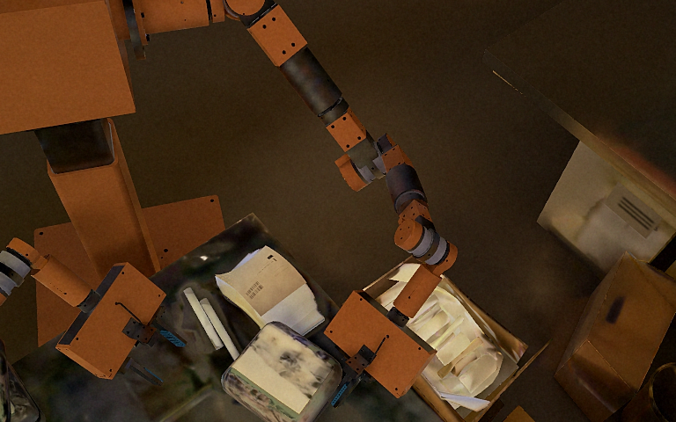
distance camera the brown carton at (x=616, y=329)
Round it. Don't use digits. -> One hundred ninety-one centimetres
Depth to the white cylinder at (x=212, y=337), please. Round it. Don't use digits. -> One hundred thirty-two centimetres
the camera and the spot at pixel (x=89, y=314) more than 40 centimetres apart? (Y/N) -> Y
In the actual world, the spot at pixel (x=353, y=91) is how far from the white cylinder at (x=212, y=337)? Round it. Don't use digits. -> One hundred sixty-eight centimetres
camera to the spot at pixel (x=395, y=372) longer than camera to the spot at pixel (x=353, y=91)? (Y/N) -> N
Now find how far the brown carton at (x=616, y=329) is from the spot at pixel (x=319, y=296). Round it. Don't use digits. -> Ninety-nine centimetres
How much distance lies between the spot at pixel (x=334, y=380) and the spot at pixel (x=507, y=336), point to point? Round it. Don't use digits. -> Forty-four centimetres
